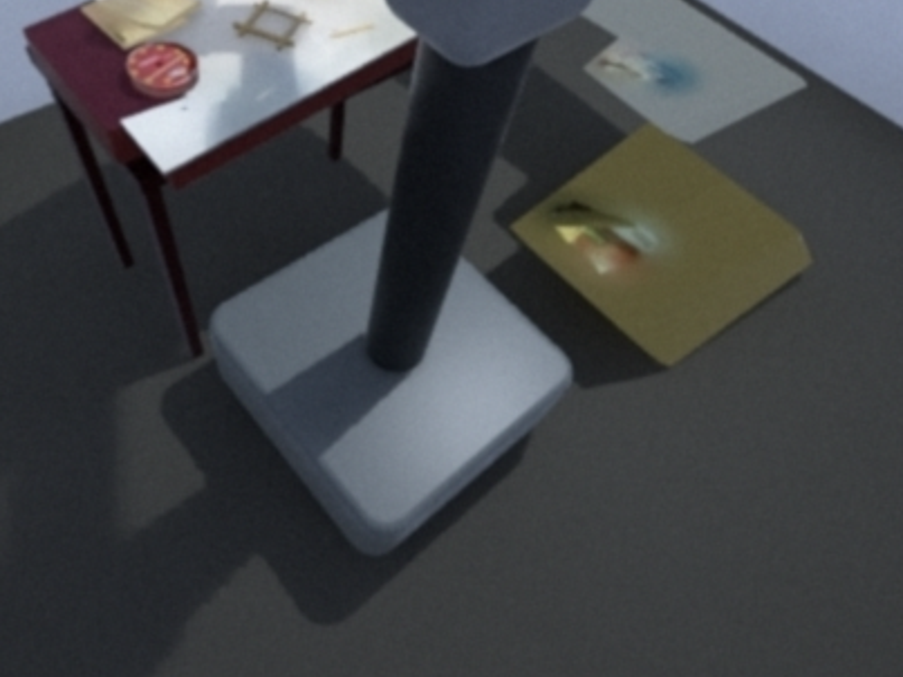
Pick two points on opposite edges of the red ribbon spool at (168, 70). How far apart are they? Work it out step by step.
Real size ≈ 10.6 cm
Endpoints: (127, 70), (198, 70)
Apparent size = 198 - 127 = 71 px
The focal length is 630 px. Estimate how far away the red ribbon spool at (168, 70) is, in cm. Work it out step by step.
Distance = focal length · real size / apparent size = 630 · 10.6 / 71 = 94.1 cm
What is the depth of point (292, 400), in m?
1.220
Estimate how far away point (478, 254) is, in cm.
178.3
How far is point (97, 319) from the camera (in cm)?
155.1
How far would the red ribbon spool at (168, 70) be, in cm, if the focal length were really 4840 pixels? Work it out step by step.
Distance = focal length · real size / apparent size = 4840 · 10.6 / 71 = 722.6 cm
